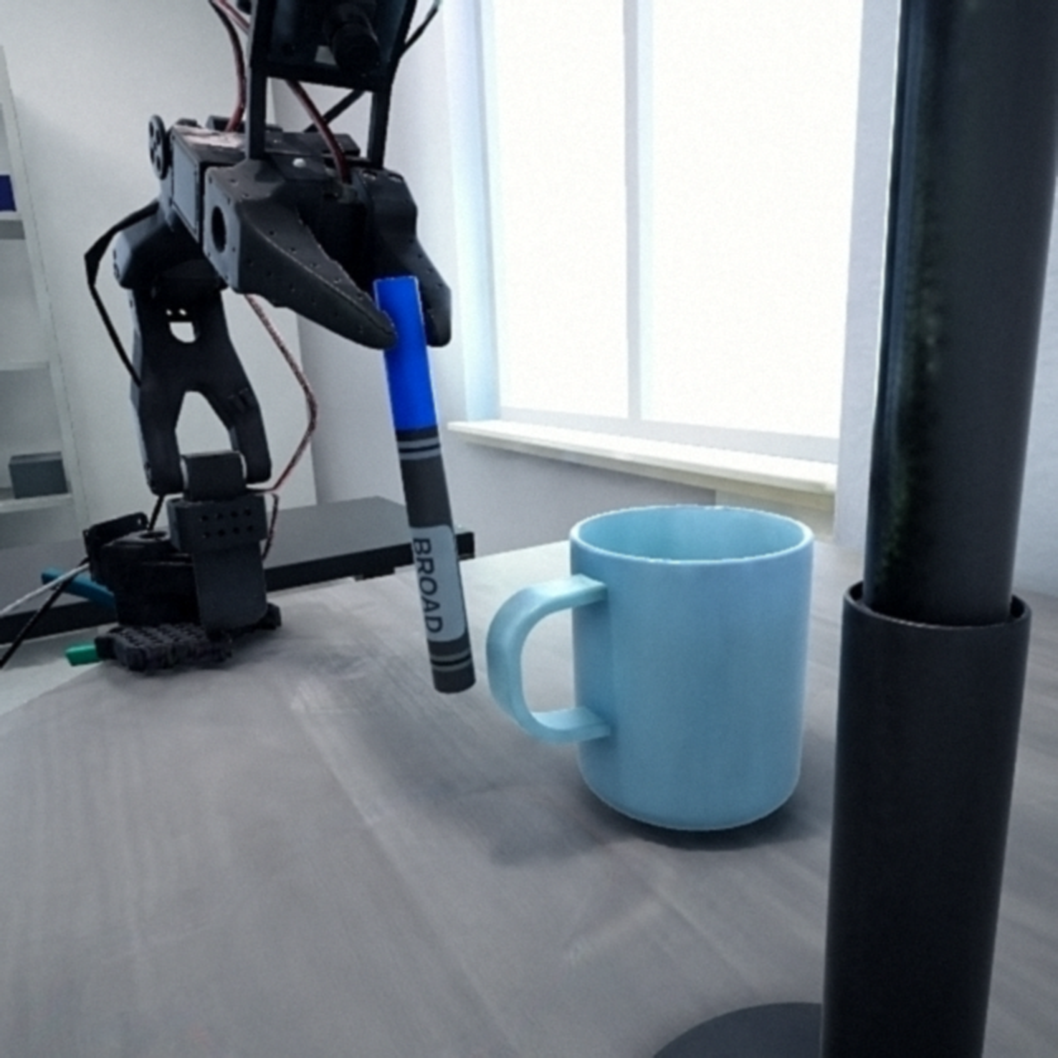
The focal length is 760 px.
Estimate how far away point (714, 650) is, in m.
0.265
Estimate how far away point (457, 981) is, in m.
0.233
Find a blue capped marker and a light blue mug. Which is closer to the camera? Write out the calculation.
Blue capped marker: at (430, 543), depth: about 24.8 cm
Light blue mug: at (683, 731), depth: about 27.4 cm
Compare the depths: 24.8 < 27.4
Answer: blue capped marker
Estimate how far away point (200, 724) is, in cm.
40.2
